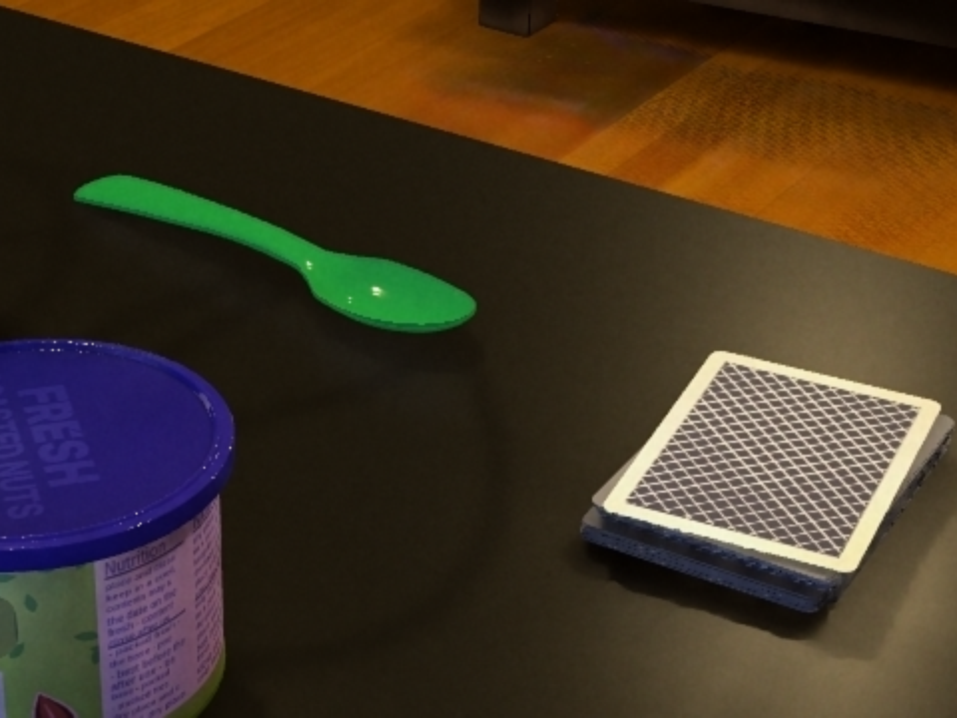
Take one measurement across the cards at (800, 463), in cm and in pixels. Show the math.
True size ~ 6.4 cm
Edge pixels: (658, 427), (899, 489)
Size in pixels = sqrt((899 - 658)**2 + (489 - 427)**2) = 249 px
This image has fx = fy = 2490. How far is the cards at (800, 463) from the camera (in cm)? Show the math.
Depth = focal length * true size / size in pixels = 2490 * 6.4 / 249 = 64.0 cm
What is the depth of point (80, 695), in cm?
52.5
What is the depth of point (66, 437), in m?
0.539
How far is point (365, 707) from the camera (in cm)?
56.0
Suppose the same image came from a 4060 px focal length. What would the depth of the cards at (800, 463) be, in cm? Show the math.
Depth = focal length * true size / size in pixels = 4060 * 6.4 / 249 = 104.4 cm
